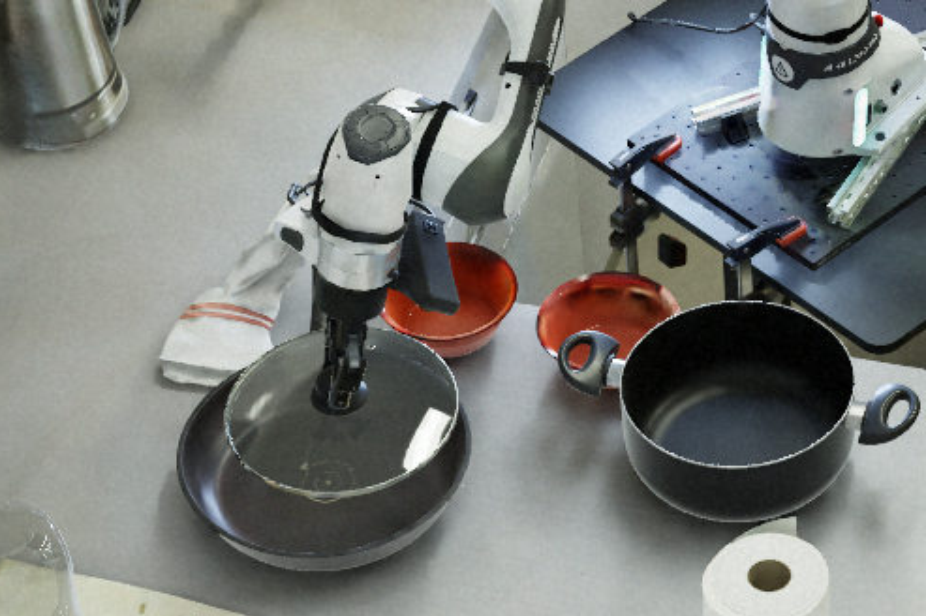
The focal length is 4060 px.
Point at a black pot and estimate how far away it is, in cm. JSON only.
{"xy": [784, 421], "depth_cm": 431.8}
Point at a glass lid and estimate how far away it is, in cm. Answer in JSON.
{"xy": [384, 453], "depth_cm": 419.2}
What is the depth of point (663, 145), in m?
4.650
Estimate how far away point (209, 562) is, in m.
4.269
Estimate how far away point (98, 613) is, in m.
4.227
